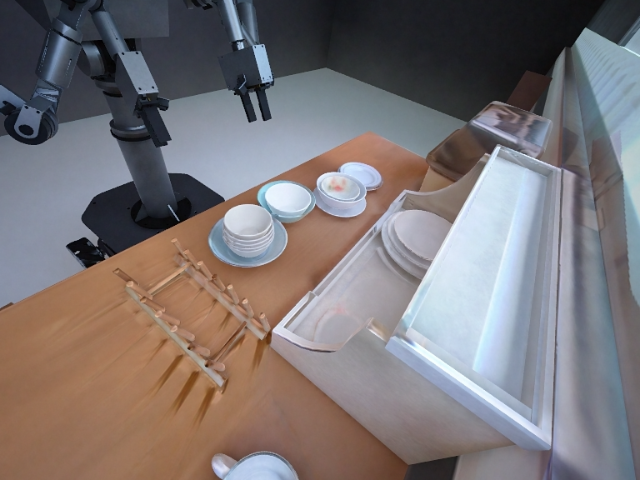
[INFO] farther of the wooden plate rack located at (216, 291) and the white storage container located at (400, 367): wooden plate rack
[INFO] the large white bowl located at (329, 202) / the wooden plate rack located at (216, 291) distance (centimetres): 37
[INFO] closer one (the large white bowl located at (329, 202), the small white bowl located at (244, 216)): small white bowl
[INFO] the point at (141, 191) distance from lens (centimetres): 109
